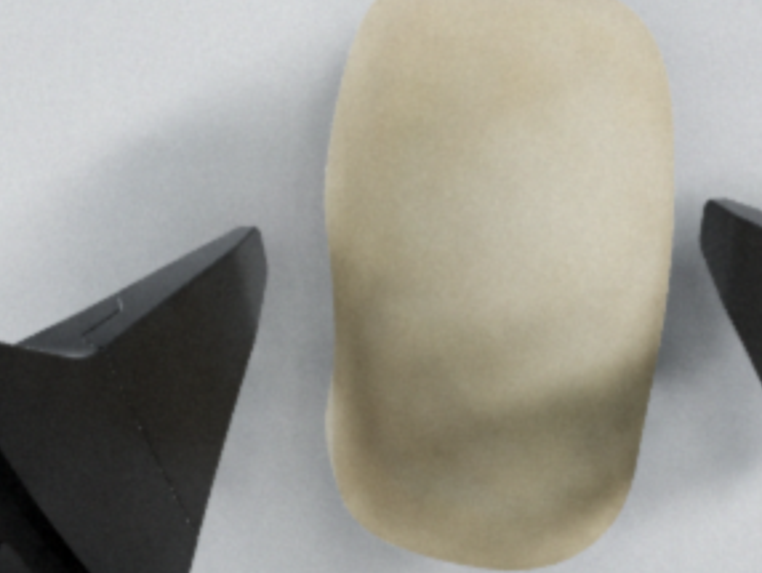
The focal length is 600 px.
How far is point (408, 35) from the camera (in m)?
0.096
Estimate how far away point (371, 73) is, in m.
0.098
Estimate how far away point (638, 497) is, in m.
0.122
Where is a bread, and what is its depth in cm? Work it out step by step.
Pixel: (499, 113)
Endpoints: (330, 270), (668, 270)
Span in pixels = 668 − 330 = 338 px
True span ≈ 5.6 cm
Depth = focal length × true span / span in pixels = 600 × 5.6 / 338 = 9.9 cm
